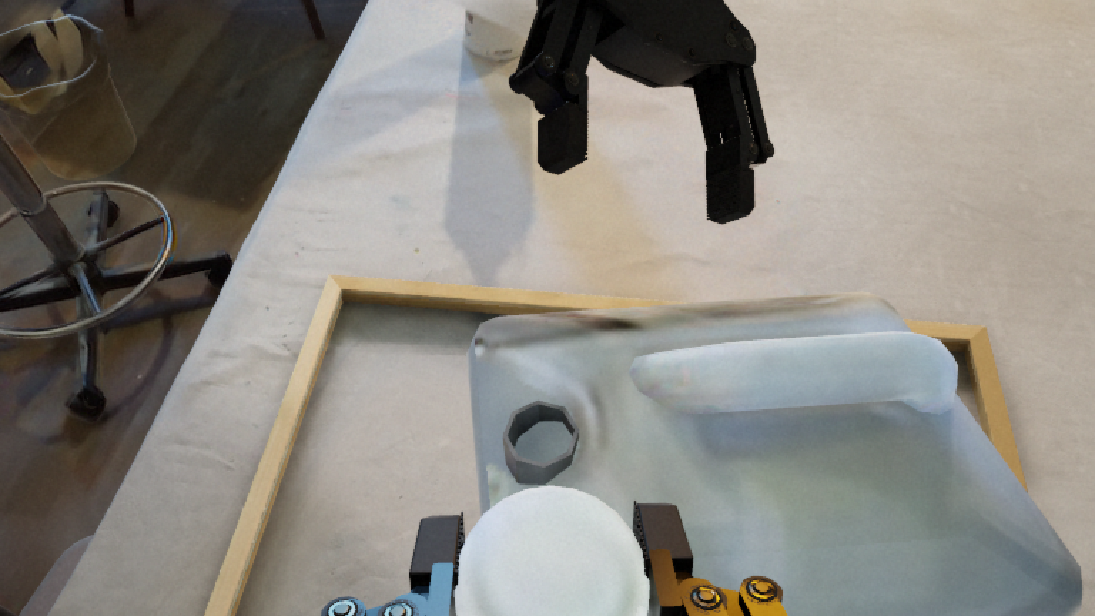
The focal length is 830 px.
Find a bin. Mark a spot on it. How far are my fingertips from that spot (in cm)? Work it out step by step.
Where the fingertips would meet: pixel (549, 535), depth ≈ 17.4 cm
Bin: pixel (69, 83), depth ≈ 174.7 cm
Forward = object depth - fingertip depth = 174.7 - 17.4 = 157.3 cm
Right of the fingertips ≈ -101.1 cm
Down from the fingertips ≈ -52.2 cm
Straight-line distance = √(forward² + right² + down²) = √(157.3² + (-101.1)² + (-52.2)²) = 194.1 cm
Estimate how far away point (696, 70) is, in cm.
31.8
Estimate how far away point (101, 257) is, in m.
1.703
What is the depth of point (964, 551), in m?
0.248
